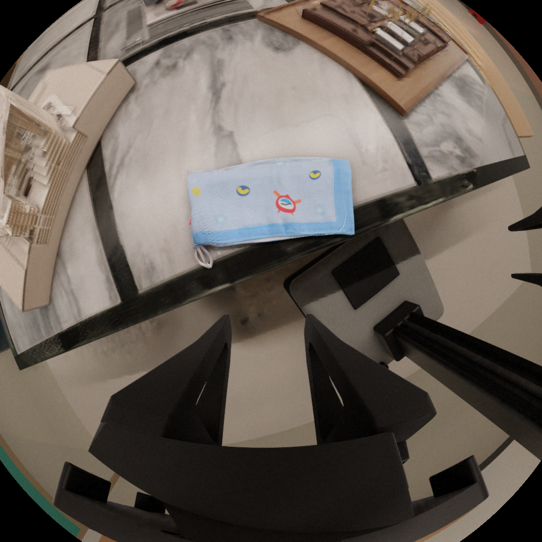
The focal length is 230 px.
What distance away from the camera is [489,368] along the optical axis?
0.254 meters

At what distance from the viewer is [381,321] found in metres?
0.678

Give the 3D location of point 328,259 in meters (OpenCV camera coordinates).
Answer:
(0.179, -0.037, 0.685)

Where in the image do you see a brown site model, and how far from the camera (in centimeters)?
(327,26), 29.7 centimeters

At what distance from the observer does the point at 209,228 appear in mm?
330

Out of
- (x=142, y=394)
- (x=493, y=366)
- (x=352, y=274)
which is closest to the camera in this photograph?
(x=142, y=394)

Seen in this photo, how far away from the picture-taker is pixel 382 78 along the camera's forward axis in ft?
1.062

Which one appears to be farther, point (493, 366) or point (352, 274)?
point (352, 274)

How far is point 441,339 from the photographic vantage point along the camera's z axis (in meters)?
0.417

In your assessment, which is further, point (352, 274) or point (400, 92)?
point (352, 274)

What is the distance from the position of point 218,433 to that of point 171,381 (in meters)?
0.047

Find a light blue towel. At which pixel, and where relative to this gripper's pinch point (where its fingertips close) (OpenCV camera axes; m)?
(266, 197), offset (-0.005, -0.138, 0.215)

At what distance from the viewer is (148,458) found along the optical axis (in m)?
0.031

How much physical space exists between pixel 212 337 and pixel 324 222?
0.293m

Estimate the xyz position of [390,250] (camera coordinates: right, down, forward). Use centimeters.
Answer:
(39.1, -6.8, 67.0)

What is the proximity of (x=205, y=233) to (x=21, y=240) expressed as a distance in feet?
1.323

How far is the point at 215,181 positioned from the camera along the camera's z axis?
1.035ft

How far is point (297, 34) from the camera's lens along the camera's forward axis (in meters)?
0.307
